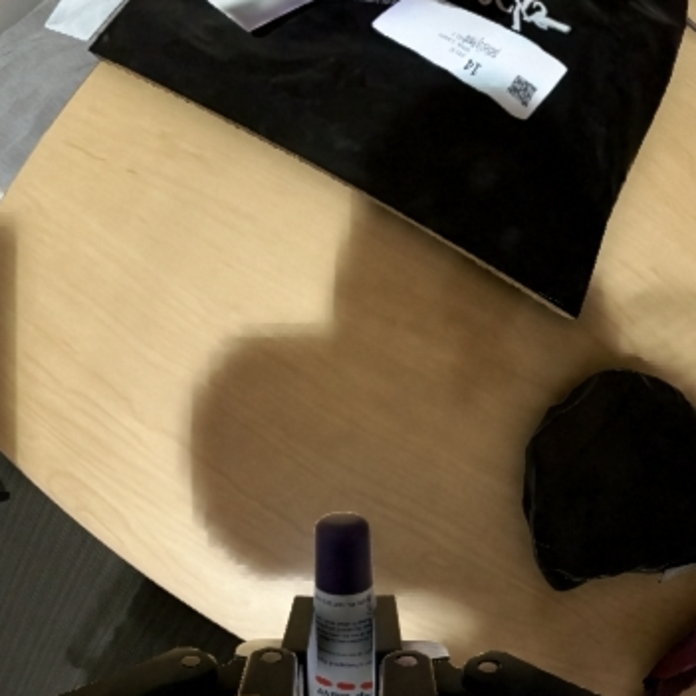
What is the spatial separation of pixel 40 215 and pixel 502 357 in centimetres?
28.0

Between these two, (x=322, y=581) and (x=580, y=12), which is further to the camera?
(x=580, y=12)

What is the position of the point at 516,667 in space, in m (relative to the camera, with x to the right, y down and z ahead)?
(0.037, 0.073, 0.093)

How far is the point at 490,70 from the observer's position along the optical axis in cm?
21.8

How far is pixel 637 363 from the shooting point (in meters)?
0.243

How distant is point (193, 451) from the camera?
246 millimetres

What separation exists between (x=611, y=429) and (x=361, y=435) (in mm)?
120

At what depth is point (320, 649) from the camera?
0.445ft

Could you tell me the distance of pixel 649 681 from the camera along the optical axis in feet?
0.740

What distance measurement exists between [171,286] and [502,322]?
17.4cm

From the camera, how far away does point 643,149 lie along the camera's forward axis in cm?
25.0

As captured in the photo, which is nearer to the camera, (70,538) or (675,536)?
(675,536)

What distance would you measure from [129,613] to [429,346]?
1116 mm

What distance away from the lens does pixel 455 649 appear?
23.6 centimetres

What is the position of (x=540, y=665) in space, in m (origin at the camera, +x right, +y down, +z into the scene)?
(0.108, 0.184, 0.233)

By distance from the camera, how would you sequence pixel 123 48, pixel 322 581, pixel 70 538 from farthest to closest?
pixel 70 538 > pixel 123 48 > pixel 322 581

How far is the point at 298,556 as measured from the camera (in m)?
0.242
